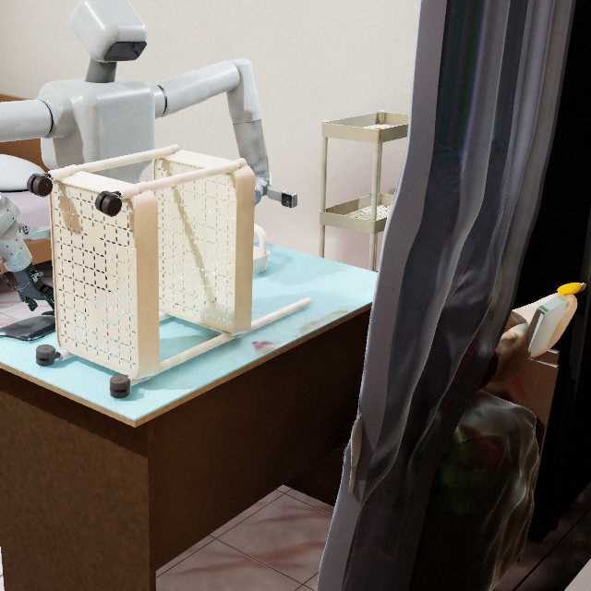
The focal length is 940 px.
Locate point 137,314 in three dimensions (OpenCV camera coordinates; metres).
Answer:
(-0.296, 0.035, 1.756)

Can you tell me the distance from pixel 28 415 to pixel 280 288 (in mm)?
707

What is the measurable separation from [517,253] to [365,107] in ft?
5.280

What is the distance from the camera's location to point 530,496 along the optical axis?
2.401m

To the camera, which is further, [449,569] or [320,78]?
[320,78]

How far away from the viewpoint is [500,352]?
2135mm

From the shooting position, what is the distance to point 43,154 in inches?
92.90

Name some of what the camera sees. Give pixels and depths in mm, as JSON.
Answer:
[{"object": "black pouch", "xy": [32, 325], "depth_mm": 2047}, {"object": "dark gray curtain", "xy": [485, 228], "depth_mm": 1873}]

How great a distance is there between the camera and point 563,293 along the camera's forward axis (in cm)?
224.3

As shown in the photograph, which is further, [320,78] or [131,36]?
[320,78]

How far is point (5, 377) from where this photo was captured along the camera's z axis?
201.5 cm

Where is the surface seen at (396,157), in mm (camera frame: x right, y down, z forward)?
(371, -506, 3439)

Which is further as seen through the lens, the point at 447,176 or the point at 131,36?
the point at 131,36

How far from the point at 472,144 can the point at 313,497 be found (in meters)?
1.525

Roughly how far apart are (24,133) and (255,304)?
66.8 cm

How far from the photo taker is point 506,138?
1.777m

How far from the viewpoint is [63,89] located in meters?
2.277

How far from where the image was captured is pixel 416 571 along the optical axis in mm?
2305
